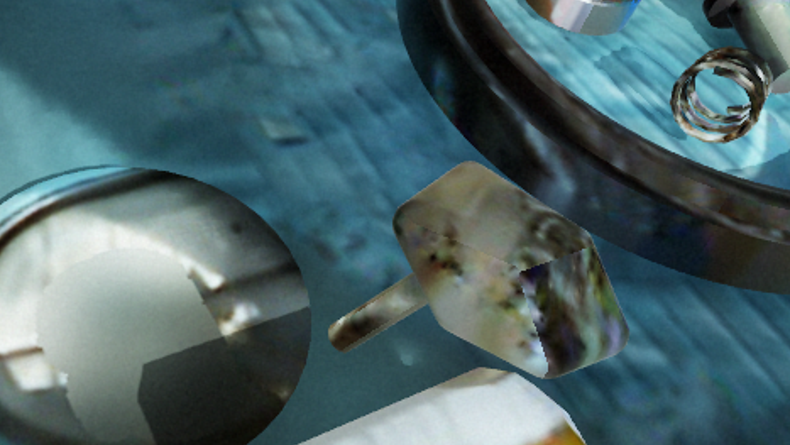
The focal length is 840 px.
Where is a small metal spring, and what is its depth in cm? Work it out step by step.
Position in the image: (745, 60)
Edges: (690, 66), (756, 123)
Span in the image = √((756 − 690)² + (123 − 66)²) = 87 px
Actual span ≈ 2.0 cm
Distance from the camera = focal length × actual span ÷ span in the image = 840 × 2.0 ÷ 87 = 19.3 cm
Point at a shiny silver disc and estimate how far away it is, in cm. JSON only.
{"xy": [153, 335], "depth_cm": 15.2}
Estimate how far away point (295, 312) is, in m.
0.16
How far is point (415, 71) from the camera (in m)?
0.21
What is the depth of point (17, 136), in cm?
18.0
